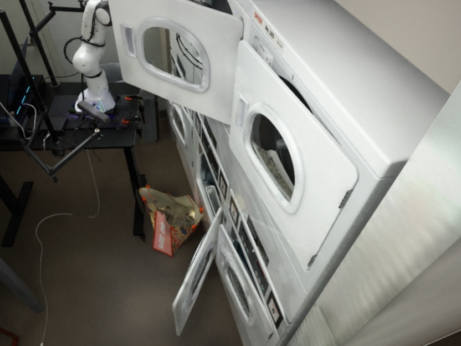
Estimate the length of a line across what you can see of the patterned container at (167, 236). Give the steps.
True size ≈ 38.7 cm
Edges: (152, 243), (173, 196)
Apparent size = √((173 - 152)² + (243 - 196)²) = 51 px
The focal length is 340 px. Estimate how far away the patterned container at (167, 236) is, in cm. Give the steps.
Depth = focal length · true size / apparent size = 340 · 38.7 / 51 = 258.0 cm
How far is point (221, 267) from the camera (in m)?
2.052
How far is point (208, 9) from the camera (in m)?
1.154
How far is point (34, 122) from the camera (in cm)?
189.0
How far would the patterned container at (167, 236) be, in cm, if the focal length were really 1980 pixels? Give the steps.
Depth = focal length · true size / apparent size = 1980 · 38.7 / 51 = 1502.5 cm
